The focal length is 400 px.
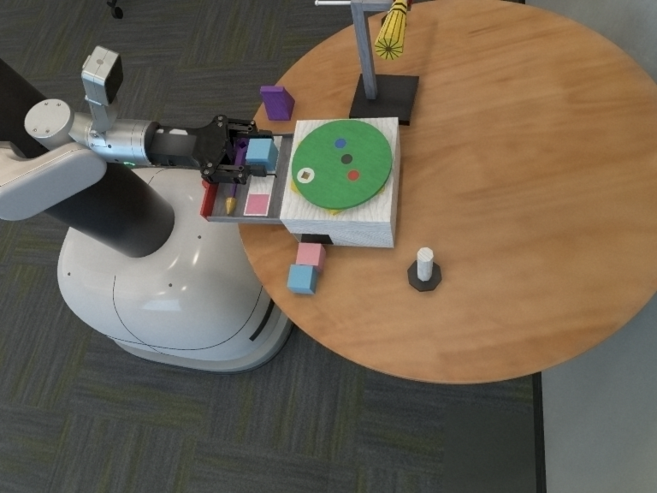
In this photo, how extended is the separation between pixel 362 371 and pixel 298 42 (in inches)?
55.03

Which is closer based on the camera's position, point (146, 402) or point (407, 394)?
point (407, 394)

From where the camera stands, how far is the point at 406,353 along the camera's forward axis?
1.562 ft

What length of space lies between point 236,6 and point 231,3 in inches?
1.48

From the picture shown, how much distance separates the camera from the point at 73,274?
1.01m

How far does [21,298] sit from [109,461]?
757mm

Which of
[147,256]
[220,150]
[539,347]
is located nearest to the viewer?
[539,347]

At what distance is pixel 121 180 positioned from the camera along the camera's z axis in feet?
2.65

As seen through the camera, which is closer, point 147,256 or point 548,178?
point 548,178

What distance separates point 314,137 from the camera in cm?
49.6

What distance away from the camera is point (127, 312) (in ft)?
3.21

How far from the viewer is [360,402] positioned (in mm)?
1195

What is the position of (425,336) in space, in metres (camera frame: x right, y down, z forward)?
(0.115, 0.107, 0.478)

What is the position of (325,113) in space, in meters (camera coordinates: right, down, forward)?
(-0.005, -0.206, 0.625)

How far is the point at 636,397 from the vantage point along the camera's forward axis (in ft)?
1.98

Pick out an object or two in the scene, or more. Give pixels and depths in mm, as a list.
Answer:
- broom [388,44]: 411 mm
- blue building block [302,274]: 506 mm
- disc [346,166]: 472 mm
- purple block [276,101]: 610 mm
- pink building block [315,252]: 513 mm

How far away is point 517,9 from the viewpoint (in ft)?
2.03

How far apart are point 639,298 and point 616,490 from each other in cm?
40.9
